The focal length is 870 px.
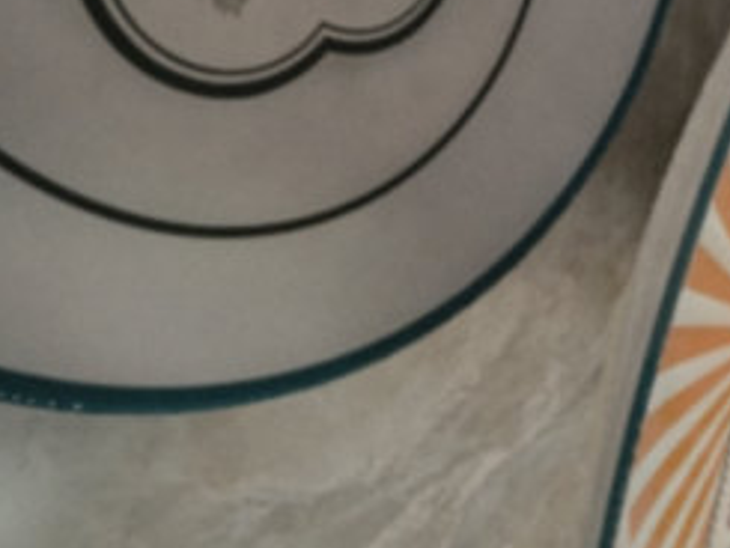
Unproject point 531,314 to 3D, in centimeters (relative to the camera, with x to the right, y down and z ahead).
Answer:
(4.8, 1.2, 24.4)

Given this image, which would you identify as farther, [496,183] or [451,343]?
[451,343]

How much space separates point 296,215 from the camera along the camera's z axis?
0.149m

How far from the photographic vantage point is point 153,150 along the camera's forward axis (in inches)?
5.23

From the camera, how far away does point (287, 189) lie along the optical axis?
0.485ft

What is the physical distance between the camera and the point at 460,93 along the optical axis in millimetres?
164

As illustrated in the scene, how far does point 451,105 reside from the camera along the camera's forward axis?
0.538 ft

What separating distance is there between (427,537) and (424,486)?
0.018 m

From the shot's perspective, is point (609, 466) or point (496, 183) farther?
point (496, 183)

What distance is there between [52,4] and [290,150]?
0.041 meters

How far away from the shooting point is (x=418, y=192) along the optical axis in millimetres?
163

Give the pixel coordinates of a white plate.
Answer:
[713, 376]

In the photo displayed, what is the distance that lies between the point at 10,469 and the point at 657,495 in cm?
10.5

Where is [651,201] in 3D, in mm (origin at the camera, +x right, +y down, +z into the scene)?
(92, -23, 268)

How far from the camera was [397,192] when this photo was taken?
16.0cm

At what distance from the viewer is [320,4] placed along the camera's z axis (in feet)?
0.461

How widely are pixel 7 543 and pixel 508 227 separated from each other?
99 millimetres
